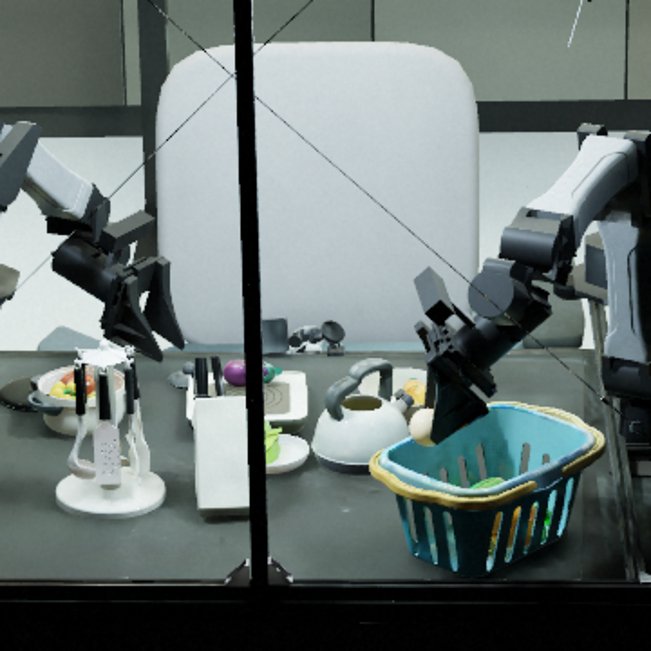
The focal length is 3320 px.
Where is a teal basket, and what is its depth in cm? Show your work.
Position in the image: (525, 424)
Opposite edges: (403, 528), (598, 430)
Span in pixels = sqrt((598 - 403)**2 + (528 - 430)**2) = 218 px
Physical span ~ 26.0 cm
Distance = focal length * physical span / span in pixels = 3320 * 26.0 / 218 = 396.0 cm
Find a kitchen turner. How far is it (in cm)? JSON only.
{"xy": [129, 402], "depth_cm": 409.1}
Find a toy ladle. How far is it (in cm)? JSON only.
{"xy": [82, 469], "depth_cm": 411.1}
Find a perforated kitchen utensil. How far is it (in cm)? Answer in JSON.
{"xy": [100, 460], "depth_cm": 410.8}
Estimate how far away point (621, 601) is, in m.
3.84
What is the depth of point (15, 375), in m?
4.55
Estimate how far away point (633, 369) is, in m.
4.16
